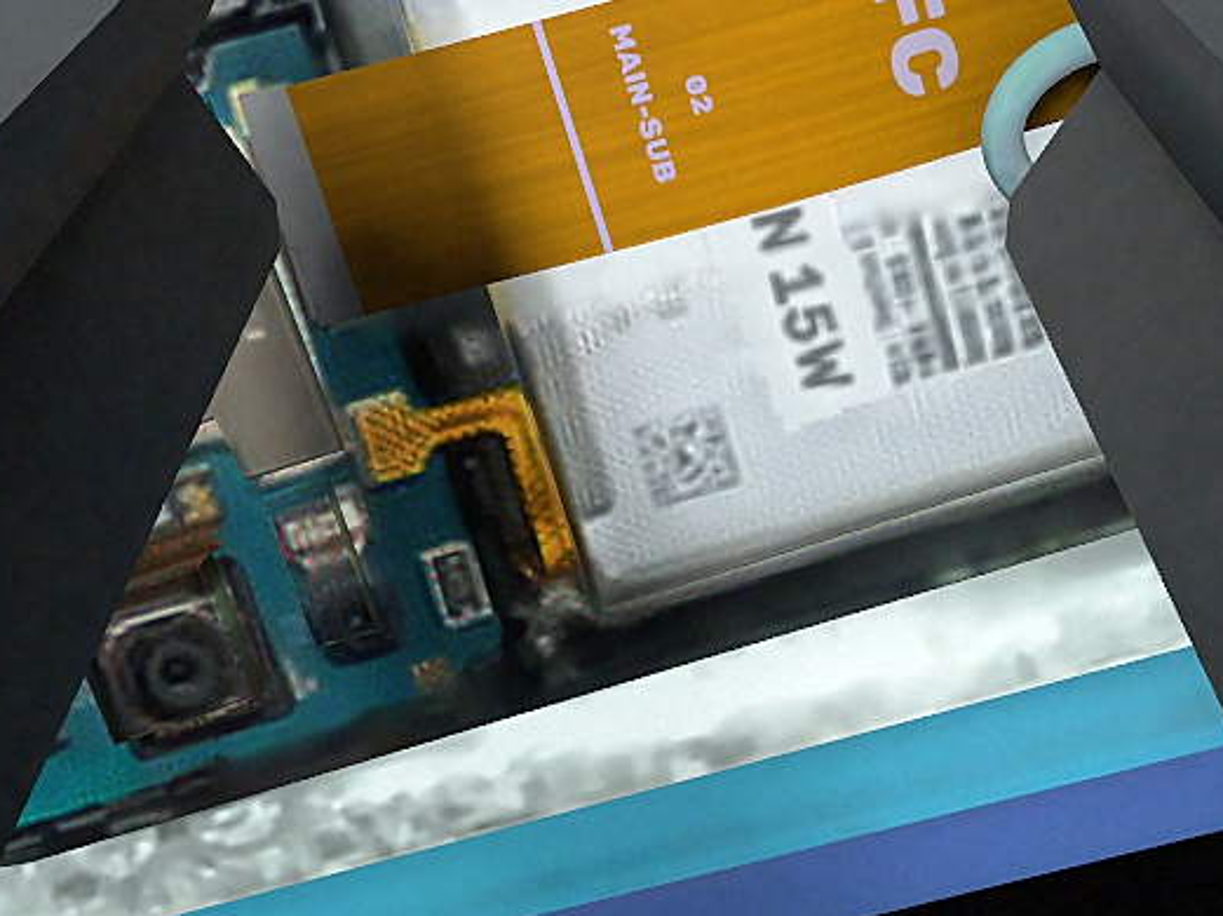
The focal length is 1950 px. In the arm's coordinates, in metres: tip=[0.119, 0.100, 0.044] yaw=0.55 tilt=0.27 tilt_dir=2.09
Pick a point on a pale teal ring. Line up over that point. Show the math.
Pale teal ring: at (1052, 57)
Going straight down, the gripper lands at: (639, 63)
Error right in the picture ≈ 0.027 m
Error up in the picture ≈ 0.001 m
Picture right, in the arm's axes = (cos(yaw), sin(yaw)) = (cos(0.55), sin(0.55)) = (0.853, 0.523)
Picture up, in the arm's axes = (-sin(yaw), cos(yaw)) = (-0.523, 0.853)
Move = error right · picture right + error up · picture up = 0.027 · (0.853, 0.523) + 0.001 · (-0.523, 0.853) = (0.023, 0.015) m
New position = tip + move = (0.119, 0.100) + (0.023, 0.015) = (0.142, 0.115) m
Distance to move = √(0.023² + 0.015²) = 0.027 m
Lined up already (within 0.02 m)? 0.027 ≥ 0.02, so no
